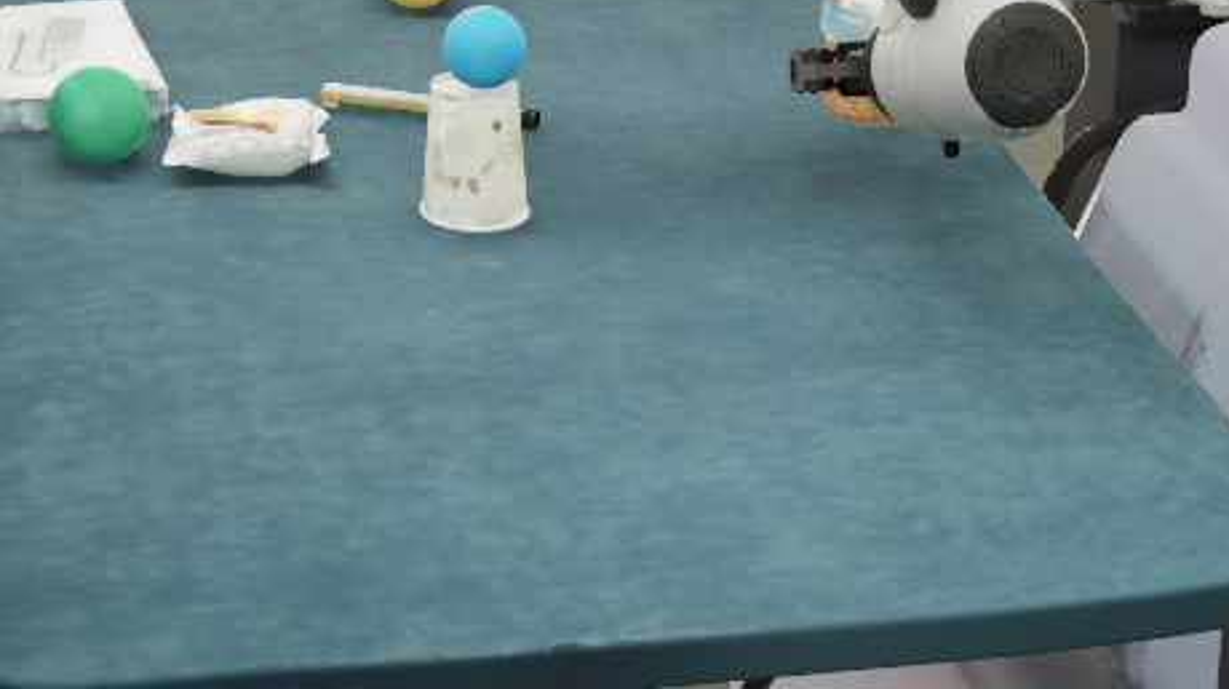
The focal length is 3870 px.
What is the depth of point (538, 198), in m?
2.402
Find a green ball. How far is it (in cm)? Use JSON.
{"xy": [102, 121], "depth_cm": 239.6}
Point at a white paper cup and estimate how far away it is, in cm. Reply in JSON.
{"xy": [463, 190], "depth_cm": 233.8}
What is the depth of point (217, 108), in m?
2.461
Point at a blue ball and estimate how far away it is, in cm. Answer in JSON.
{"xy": [471, 41], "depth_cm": 232.2}
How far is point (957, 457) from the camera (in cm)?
206.9
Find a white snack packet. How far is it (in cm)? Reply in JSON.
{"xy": [220, 148], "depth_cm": 239.8}
